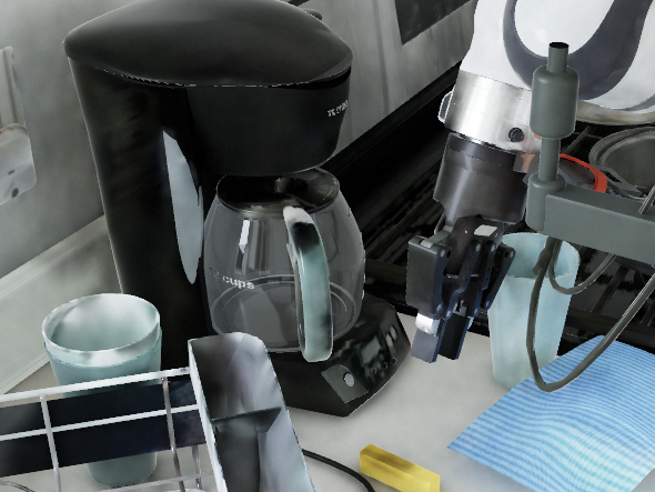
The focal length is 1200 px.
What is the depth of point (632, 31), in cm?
78.0
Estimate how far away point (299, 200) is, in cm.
105.2
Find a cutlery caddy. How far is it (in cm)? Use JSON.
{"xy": [269, 442], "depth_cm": 84.4}
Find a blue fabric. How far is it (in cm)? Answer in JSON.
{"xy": [607, 415], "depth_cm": 103.9}
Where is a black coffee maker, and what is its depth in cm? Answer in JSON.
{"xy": [227, 82], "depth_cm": 94.2}
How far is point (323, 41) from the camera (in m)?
1.016
